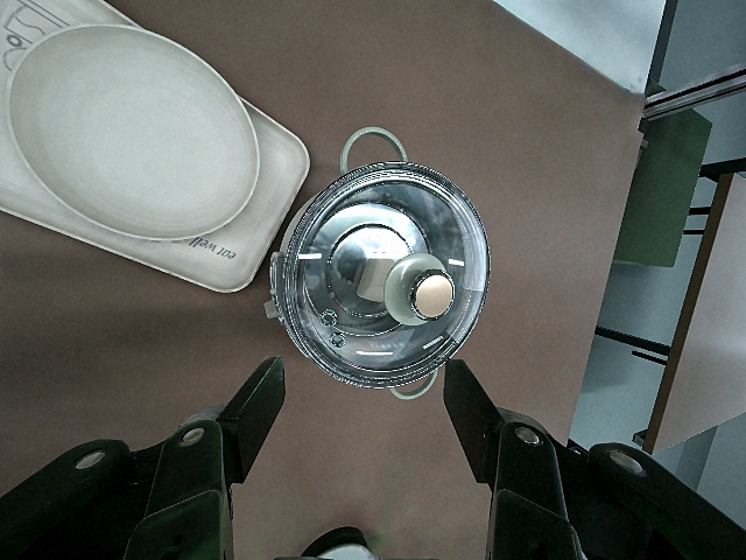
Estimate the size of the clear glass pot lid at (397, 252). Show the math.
True size ≈ 21.2 cm
Opposite edges: (355, 378), (423, 175)
Apparent size = √((423 - 355)² + (378 - 175)²) = 214 px
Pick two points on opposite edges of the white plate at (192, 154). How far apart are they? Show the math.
True size ≈ 19.8 cm
Opposite edges: (88, 220), (176, 43)
Apparent size = √((176 - 88)² + (220 - 43)²) = 198 px
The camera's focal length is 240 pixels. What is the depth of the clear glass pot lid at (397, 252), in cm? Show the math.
Distance = focal length · true size / apparent size = 240 · 21.2 / 214 = 23.8 cm
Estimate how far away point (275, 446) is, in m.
0.381
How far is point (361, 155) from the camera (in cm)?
35.5
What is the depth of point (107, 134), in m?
0.250
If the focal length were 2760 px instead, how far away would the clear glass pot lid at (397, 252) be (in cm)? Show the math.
Distance = focal length · true size / apparent size = 2760 · 21.2 / 214 = 273.4 cm
